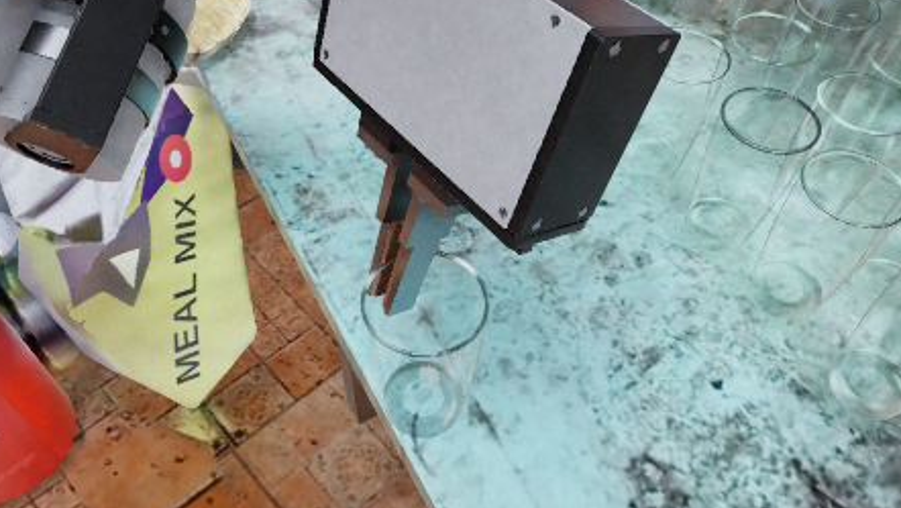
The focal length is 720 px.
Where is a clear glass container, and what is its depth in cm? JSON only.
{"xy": [740, 194], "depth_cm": 46.6}
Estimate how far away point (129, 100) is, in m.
0.384
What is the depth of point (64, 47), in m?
0.343
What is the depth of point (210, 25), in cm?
62.6
